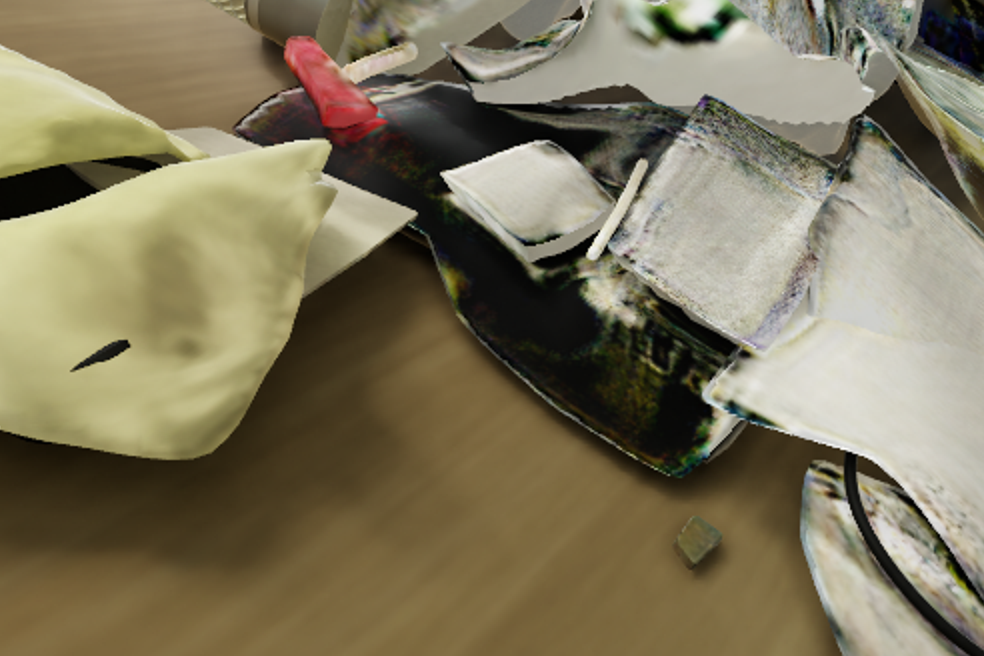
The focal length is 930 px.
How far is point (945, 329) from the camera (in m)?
0.46
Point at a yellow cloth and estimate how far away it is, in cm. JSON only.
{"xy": [177, 255], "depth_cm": 28.9}
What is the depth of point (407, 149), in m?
0.44
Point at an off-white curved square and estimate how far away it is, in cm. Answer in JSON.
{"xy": [507, 191], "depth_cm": 41.9}
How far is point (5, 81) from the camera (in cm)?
31.8
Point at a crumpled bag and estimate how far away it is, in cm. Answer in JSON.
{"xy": [731, 51], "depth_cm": 49.7}
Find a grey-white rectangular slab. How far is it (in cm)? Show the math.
Location: (711, 241)
Endpoints: (634, 168), (815, 271)
Size in pixels = sqrt((815 - 634)^2 + (271 - 168)^2) = 208 px
True size: about 10.0 cm
Distance from the camera = focal length * true size / size in pixels = 930 * 10.0 / 208 = 44.7 cm
